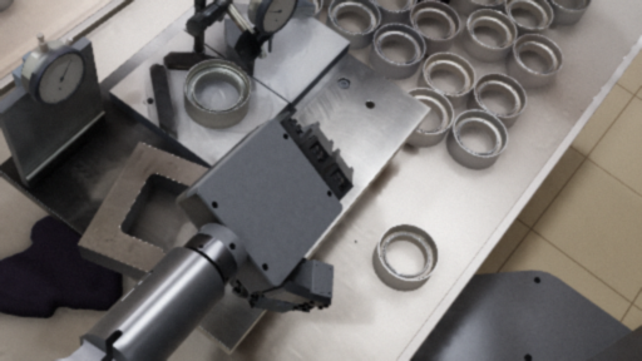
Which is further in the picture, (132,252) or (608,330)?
(608,330)

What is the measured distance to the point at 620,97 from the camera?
2096 millimetres

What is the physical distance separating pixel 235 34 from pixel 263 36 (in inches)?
2.72

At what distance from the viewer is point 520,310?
1278 millimetres

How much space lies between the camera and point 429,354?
1.215m

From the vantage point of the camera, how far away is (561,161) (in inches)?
77.01

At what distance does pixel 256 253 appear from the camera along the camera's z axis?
21.56 inches

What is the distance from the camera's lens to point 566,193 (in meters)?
1.908

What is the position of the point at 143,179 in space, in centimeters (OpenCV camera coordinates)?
(-17.4, -0.1, 73.6)

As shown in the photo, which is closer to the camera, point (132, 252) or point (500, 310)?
point (132, 252)

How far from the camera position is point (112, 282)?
783 millimetres

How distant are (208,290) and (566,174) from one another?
1599 millimetres

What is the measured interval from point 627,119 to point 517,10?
112.1 cm

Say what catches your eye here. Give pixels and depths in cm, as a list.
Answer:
- silver metal ring [390, 236]: 85.4 cm

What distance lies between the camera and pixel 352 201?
0.795 m

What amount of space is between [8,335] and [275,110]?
1.173 feet

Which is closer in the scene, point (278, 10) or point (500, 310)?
point (278, 10)

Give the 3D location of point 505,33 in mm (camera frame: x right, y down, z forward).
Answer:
(255, -203, 1034)
